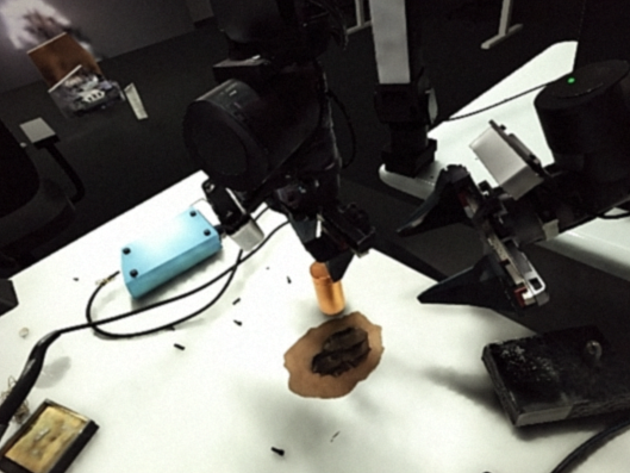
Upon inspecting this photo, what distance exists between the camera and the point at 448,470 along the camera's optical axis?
29.5 centimetres

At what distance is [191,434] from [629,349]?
2.215 ft

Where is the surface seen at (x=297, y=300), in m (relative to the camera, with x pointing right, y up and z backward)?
(-0.022, -0.079, -0.455)

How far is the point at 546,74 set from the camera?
789 mm

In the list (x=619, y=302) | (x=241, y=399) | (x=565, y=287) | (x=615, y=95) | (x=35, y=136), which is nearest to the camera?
(x=615, y=95)

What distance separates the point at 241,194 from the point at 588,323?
0.653 metres

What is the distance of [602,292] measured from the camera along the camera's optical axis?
0.558m

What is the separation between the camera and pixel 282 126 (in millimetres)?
220

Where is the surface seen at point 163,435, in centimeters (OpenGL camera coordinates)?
(-14.6, -19.2, -36.1)

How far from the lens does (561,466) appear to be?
0.273 meters

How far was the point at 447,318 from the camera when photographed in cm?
39.7

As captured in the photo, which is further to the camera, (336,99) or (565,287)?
(565,287)

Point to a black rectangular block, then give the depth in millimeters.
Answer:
(532, 387), 300 millimeters

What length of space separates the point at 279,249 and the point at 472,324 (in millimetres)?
276

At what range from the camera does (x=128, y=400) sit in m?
0.396

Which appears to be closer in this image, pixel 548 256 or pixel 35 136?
pixel 548 256

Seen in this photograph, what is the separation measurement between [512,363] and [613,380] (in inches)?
3.01

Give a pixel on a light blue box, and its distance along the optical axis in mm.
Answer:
(162,254), 505 mm

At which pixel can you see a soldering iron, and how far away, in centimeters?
(11, 400), 32.3 centimeters

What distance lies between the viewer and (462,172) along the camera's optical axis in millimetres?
361
